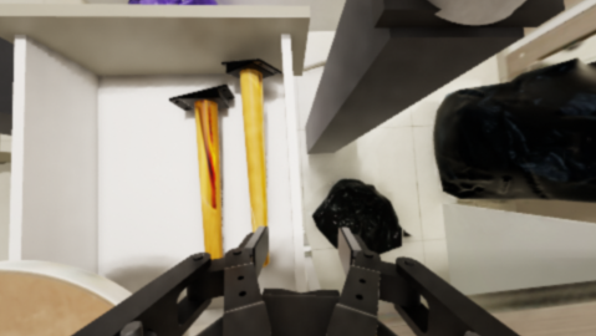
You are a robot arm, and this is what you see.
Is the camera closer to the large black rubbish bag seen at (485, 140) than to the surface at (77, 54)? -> No
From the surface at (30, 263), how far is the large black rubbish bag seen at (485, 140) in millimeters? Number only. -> 1091
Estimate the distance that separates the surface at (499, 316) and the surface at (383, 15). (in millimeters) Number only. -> 283
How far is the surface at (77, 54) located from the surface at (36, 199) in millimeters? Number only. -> 200
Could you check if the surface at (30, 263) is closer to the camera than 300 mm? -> Yes
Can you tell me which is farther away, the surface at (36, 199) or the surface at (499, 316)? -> surface at (36, 199)
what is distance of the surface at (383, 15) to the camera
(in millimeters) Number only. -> 165
